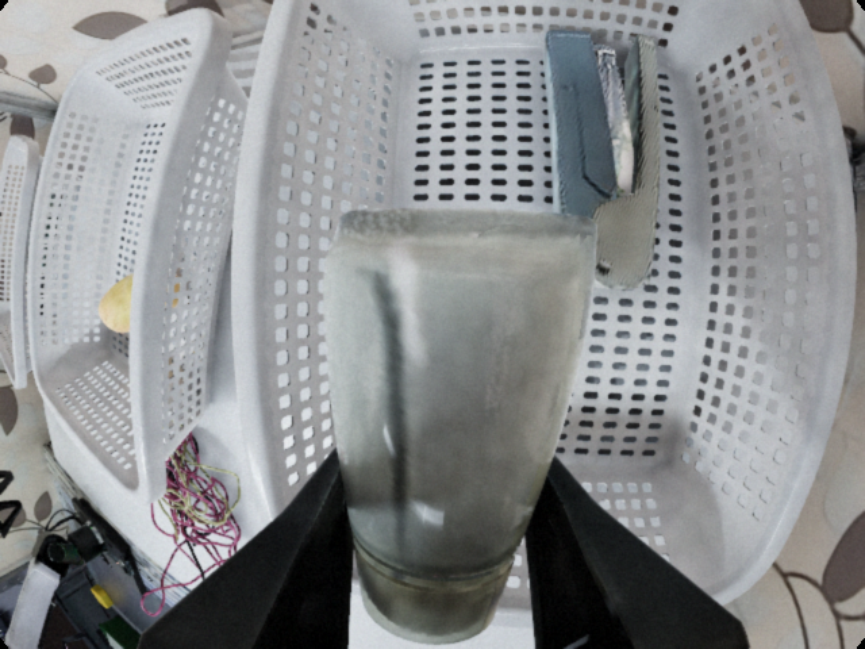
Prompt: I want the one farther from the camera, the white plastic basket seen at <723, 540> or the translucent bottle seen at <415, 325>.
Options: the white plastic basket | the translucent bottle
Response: the white plastic basket

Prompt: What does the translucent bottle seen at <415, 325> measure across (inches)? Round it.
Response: 2 inches

